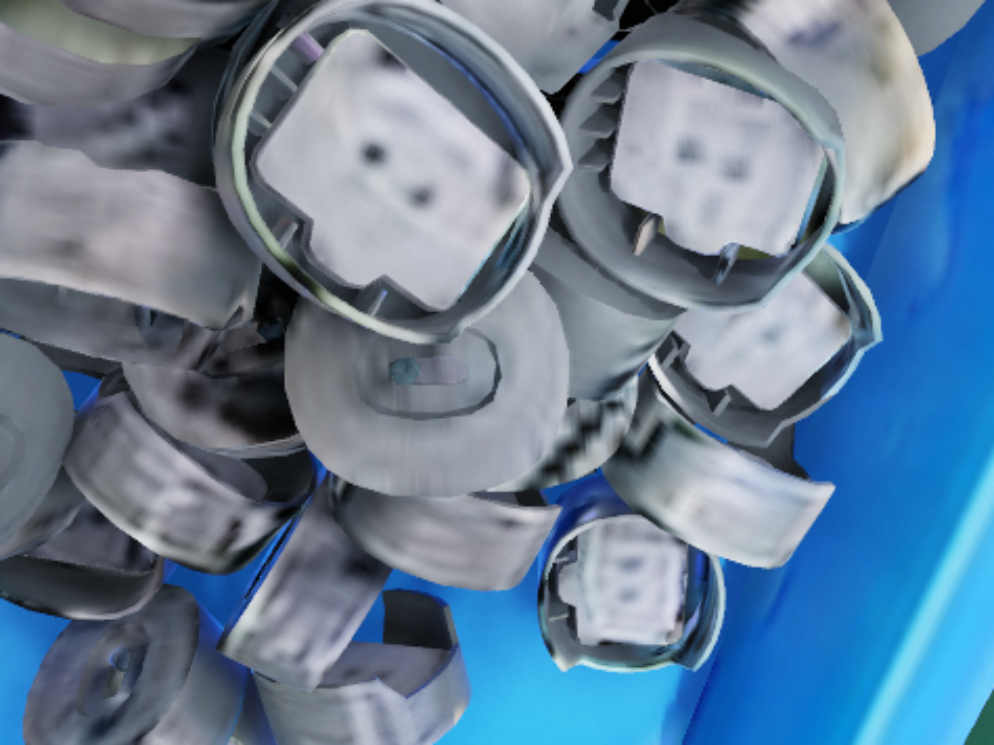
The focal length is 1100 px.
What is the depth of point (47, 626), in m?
0.163
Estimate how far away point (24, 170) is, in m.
0.097
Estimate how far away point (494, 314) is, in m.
0.106
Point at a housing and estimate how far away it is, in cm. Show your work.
Position in the image: (363, 210)
Edge pixels: (256, 54), (525, 269)
Span in the image = sqrt((525 - 256)^2 + (269 - 54)^2) = 344 px
Physical span: about 2.8 cm
Distance = focal length * physical span / span in the image = 1100 * 2.8 / 344 = 9.0 cm
